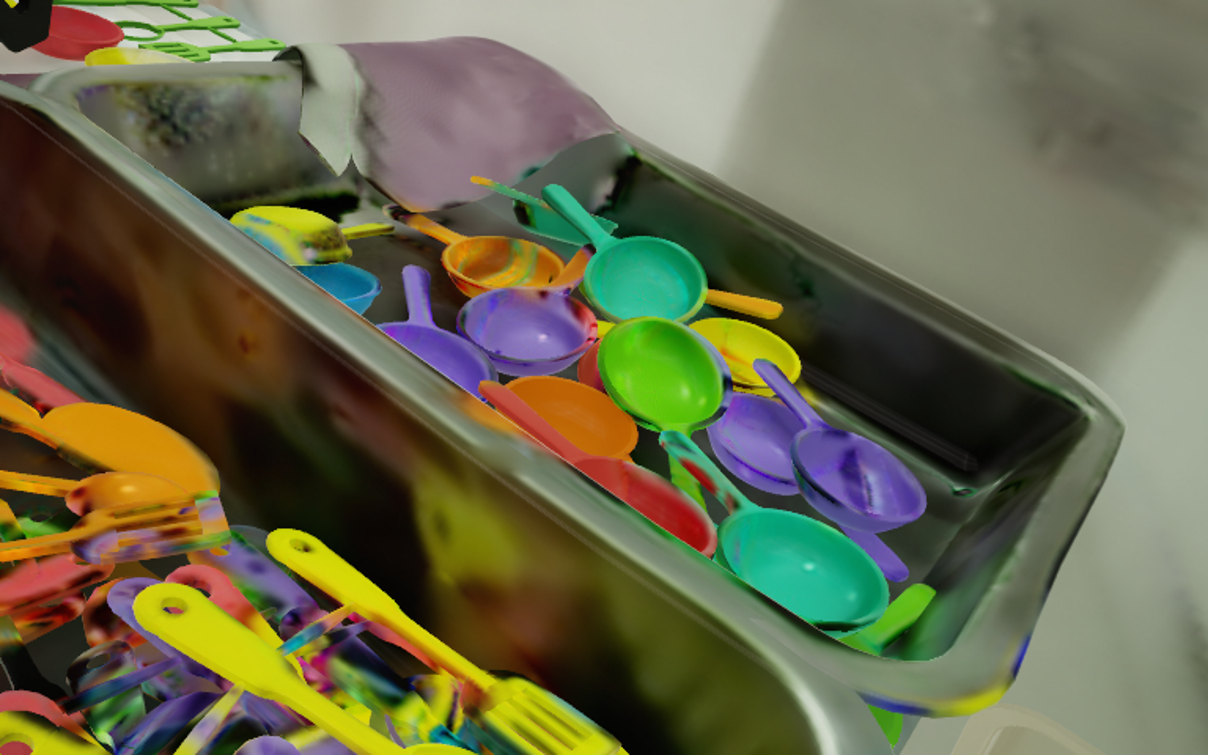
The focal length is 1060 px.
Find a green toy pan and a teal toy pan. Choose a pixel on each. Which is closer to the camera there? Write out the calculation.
Green toy pan: at (666, 387), depth ~ 32.9 cm
Teal toy pan: at (535, 209), depth ~ 38.7 cm
Comparison: 32.9 < 38.7
Closer: green toy pan
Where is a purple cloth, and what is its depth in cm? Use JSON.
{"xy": [450, 123], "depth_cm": 40.4}
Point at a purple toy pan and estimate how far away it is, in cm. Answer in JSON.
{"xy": [567, 324], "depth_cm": 34.7}
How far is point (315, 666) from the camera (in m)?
0.19
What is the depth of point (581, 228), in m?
0.37
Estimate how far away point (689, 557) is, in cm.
20.9
